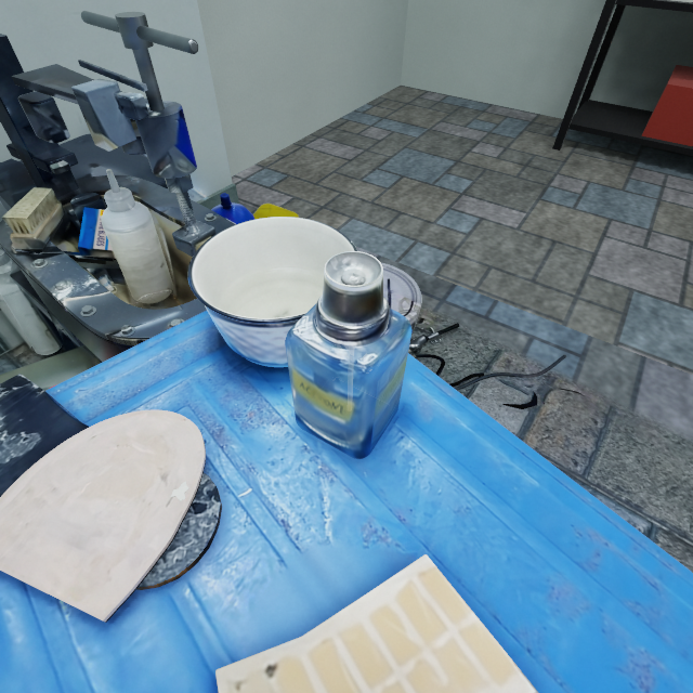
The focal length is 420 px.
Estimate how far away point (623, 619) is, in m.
0.209
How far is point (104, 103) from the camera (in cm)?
34.7
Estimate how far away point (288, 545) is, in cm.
23.0
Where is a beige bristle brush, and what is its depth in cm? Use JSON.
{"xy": [43, 216], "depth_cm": 57.4}
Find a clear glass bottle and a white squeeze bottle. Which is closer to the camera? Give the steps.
Clear glass bottle: pixel (366, 384), depth ≈ 20.6 cm
White squeeze bottle: pixel (132, 243), depth ≈ 54.3 cm
Depths: 20.6 < 54.3
Closer: clear glass bottle
